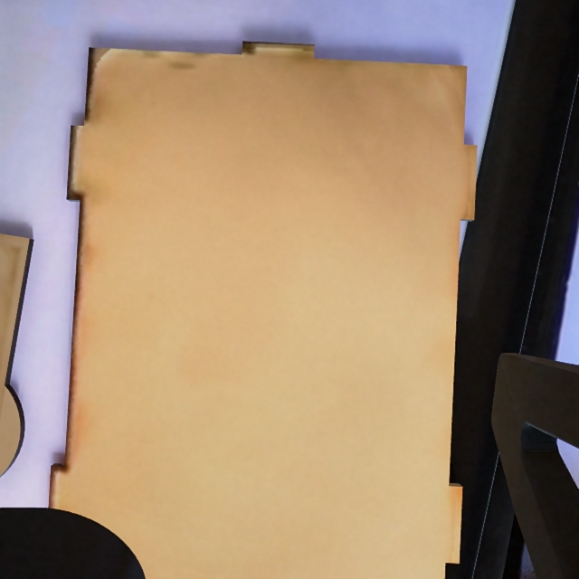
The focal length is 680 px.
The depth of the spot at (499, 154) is 14.8 cm.
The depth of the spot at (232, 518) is 14.3 cm.
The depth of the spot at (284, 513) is 14.3 cm.
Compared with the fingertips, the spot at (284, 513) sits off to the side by 0.9 cm right.
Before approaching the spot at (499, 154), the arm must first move 5.6 cm right and 3.4 cm up.
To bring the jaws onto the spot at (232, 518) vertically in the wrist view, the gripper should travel 3.6 cm down.
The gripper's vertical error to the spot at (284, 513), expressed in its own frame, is 3.5 cm down.
